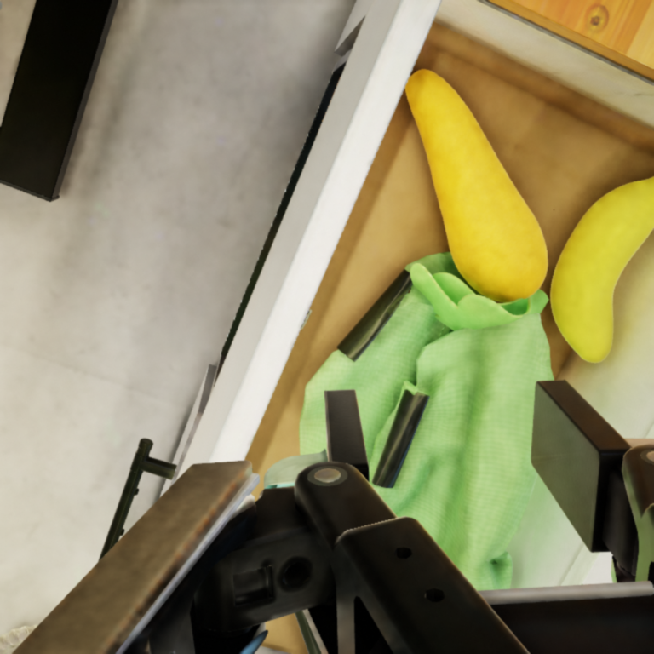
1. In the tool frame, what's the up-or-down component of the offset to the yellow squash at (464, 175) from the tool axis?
4.0 centimetres up
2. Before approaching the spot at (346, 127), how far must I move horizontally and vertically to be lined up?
1.5 centimetres to the left / 6.1 centimetres up
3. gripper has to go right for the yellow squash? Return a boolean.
true
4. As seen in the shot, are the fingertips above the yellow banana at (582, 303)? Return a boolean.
false
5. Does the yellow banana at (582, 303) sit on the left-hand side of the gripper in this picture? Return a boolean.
false
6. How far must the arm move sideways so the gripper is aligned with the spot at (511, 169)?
6.6 centimetres to the right
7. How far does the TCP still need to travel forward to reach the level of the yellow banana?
~16.3 centimetres
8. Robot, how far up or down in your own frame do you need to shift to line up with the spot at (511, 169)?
4.0 centimetres up
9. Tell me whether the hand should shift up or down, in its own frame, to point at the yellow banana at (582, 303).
down
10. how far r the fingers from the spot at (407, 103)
~19.1 centimetres
